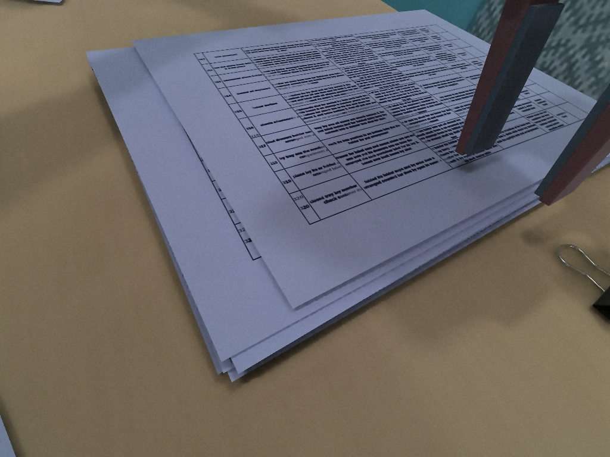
Farther one, the paper sheet at (288, 332) or the black binder clip at (601, 304)? Answer in JSON. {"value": "black binder clip"}
Farther one, the point at (245, 214) or the point at (558, 266)? Answer in JSON. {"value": "point at (558, 266)"}
Farther one, the point at (580, 16) or the point at (64, 436)? Answer in JSON. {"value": "point at (580, 16)"}
Farther one, the point at (374, 428) or the point at (456, 313)? Answer in JSON. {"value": "point at (456, 313)"}
Can you tell how far the point at (342, 187) is from the camera? Give it in cm. Answer in JSON. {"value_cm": 14.6}
If you stretched a string from the paper sheet at (288, 332) straight to the black binder clip at (601, 304), how long would it be? Give it in cm. Answer in JSON. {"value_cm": 13.4}
Next, the distance between the point at (342, 187) and the point at (456, 313). Give it in cm. Answer in JSON. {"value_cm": 7.1}
Based on this photo, what's the distance between the point at (64, 436) and the point at (374, 428)? Give it in cm. Answer in JSON. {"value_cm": 9.2}
